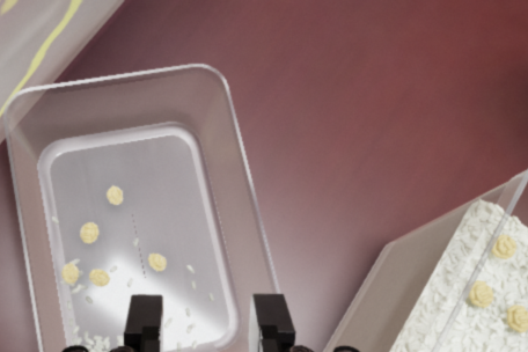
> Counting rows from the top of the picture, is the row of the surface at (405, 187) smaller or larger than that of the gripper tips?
smaller
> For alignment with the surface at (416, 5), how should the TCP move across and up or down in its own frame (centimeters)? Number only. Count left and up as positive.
-13.5, 5.1
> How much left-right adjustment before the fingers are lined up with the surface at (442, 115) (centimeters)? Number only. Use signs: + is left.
-14.4
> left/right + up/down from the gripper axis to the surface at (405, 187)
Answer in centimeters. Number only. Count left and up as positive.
-11.7, -3.8
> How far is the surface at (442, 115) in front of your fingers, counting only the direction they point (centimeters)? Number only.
21.5
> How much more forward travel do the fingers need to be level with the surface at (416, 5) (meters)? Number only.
0.260
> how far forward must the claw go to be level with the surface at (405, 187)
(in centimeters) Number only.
18.5
